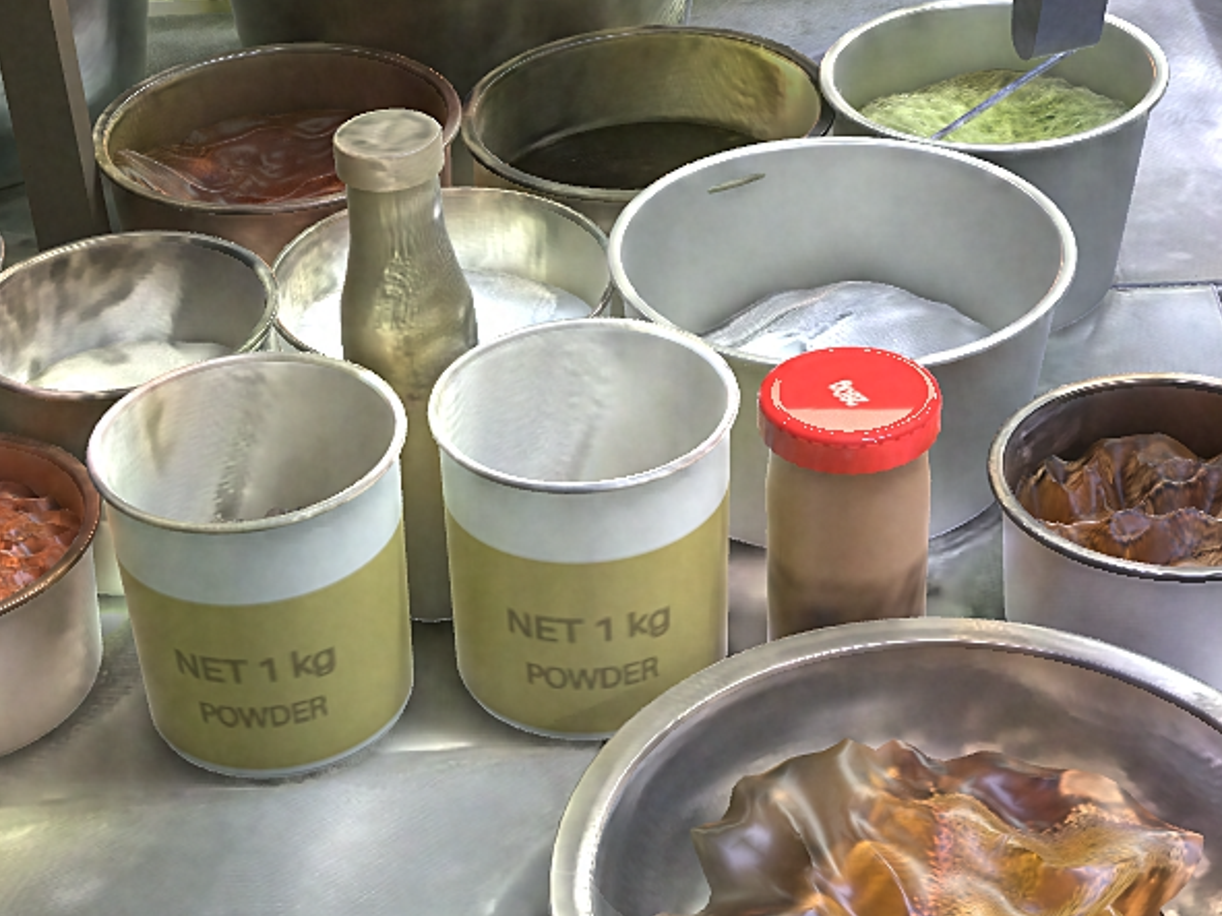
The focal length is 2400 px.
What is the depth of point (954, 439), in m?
0.980
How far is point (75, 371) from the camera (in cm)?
109.1
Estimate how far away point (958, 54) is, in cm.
120.4
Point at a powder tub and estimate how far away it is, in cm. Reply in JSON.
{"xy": [222, 480], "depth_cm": 96.8}
